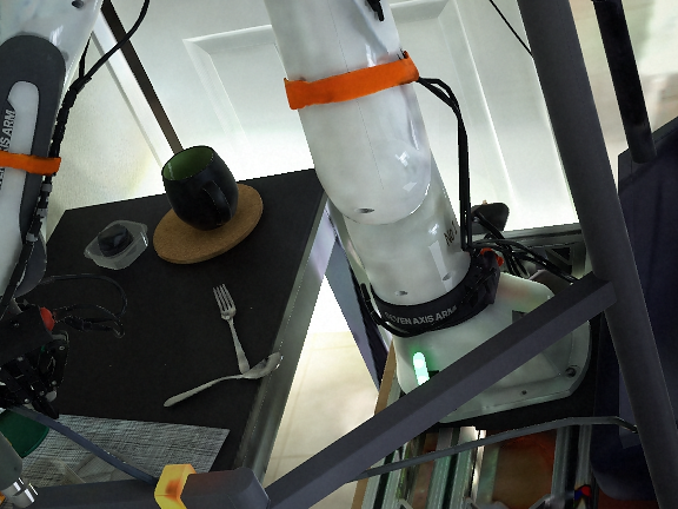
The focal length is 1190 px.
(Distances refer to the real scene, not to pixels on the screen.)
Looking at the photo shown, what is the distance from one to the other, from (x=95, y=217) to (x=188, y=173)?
0.769 feet

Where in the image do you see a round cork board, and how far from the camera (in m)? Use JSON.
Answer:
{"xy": [171, 242], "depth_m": 1.829}

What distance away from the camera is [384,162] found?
1.056m

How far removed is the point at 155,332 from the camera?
168.2 centimetres

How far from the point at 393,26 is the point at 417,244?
0.749 feet

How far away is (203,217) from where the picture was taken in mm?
1777

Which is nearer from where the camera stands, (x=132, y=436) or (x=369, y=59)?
(x=369, y=59)

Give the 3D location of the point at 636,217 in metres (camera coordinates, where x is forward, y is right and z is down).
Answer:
(1.321, 0.328, -0.041)

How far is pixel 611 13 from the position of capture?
4.167ft

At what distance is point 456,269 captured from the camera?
4.057 feet

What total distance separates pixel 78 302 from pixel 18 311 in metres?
0.563

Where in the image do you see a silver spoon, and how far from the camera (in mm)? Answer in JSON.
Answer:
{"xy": [260, 368], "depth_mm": 1540}

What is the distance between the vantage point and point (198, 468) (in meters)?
1.440

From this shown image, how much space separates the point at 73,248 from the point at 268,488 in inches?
48.79

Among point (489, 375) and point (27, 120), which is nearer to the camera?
point (489, 375)

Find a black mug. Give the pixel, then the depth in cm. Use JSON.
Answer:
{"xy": [210, 194], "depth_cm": 173.3}

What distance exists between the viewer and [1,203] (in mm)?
1041

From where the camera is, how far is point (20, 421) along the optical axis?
53.22 inches

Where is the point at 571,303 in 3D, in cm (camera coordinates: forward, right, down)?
(81.2, 15.8, 3.3)

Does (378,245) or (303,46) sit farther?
(378,245)
